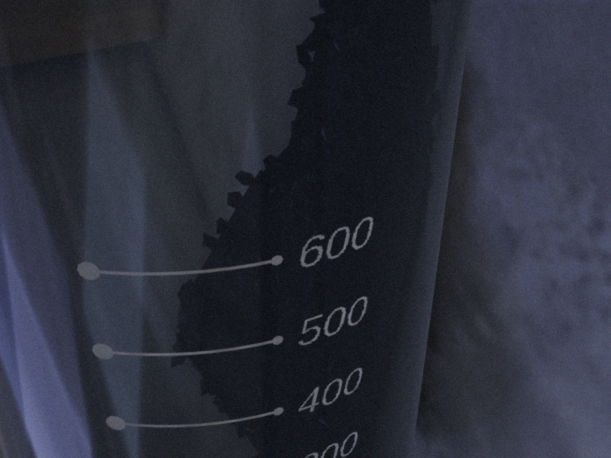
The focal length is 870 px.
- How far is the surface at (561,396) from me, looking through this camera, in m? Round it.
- about 0.15 m
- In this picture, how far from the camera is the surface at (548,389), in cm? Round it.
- about 15 cm
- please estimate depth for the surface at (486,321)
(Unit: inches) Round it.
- about 6 in
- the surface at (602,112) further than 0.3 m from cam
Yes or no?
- no
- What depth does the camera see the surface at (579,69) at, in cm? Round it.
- about 13 cm
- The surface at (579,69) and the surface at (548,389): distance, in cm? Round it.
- about 6 cm
